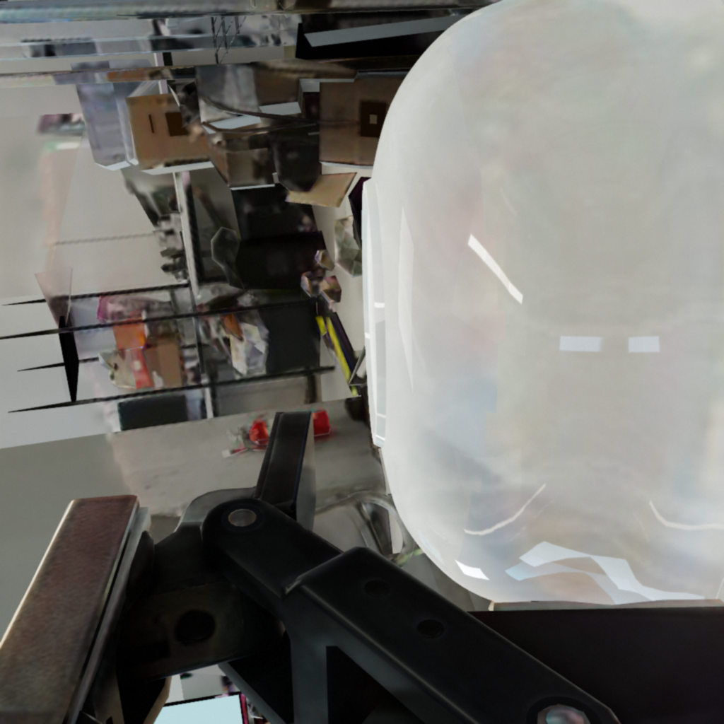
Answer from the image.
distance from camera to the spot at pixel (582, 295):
14.3 cm.
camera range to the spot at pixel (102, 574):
9.6 cm.
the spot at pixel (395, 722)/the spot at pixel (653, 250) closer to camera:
The spot at pixel (395, 722).
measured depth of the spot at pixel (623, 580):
16.4 cm.
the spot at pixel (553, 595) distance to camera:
17.8 cm.
